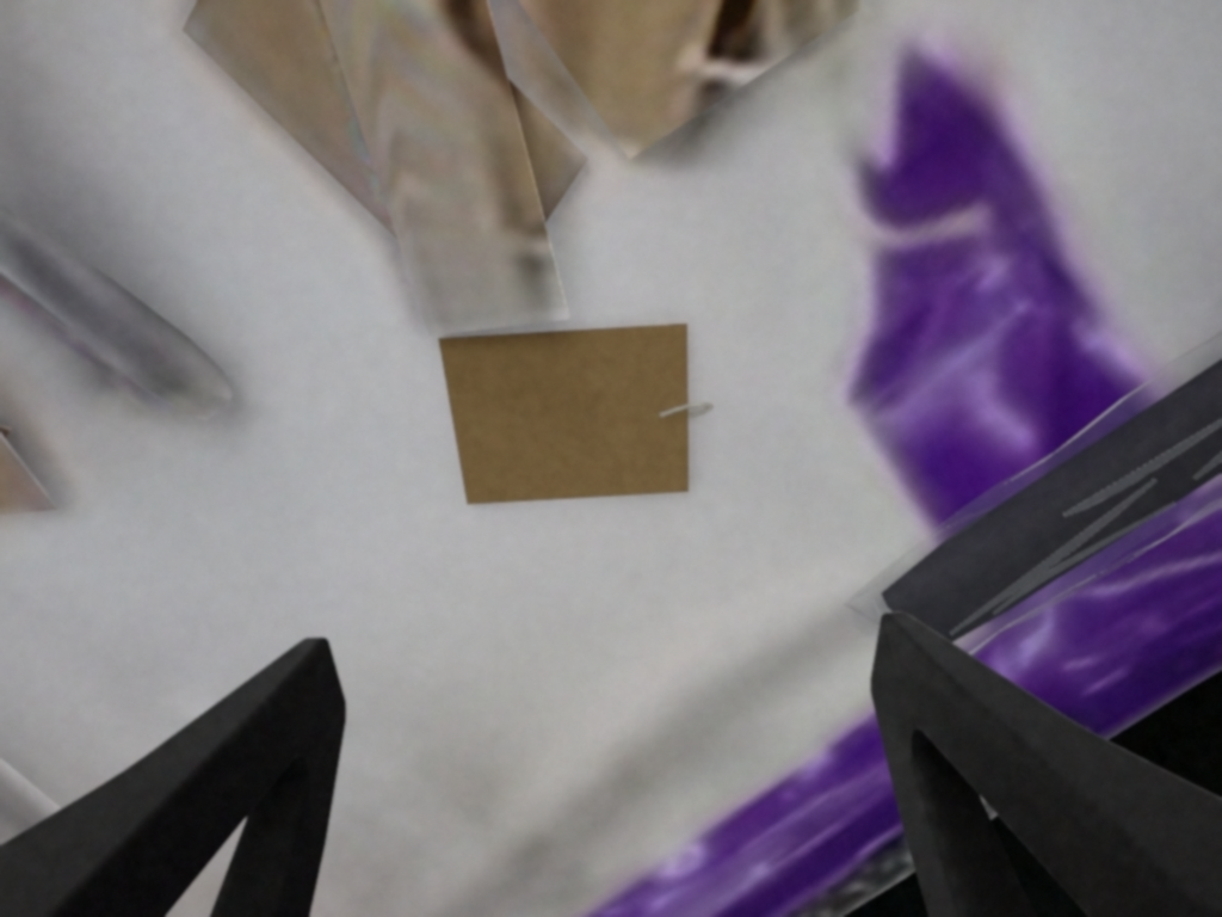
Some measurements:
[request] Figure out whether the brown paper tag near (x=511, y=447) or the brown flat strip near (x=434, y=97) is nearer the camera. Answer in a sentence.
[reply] Pretty sure it's the brown flat strip.
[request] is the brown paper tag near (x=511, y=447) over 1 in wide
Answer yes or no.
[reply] Yes.
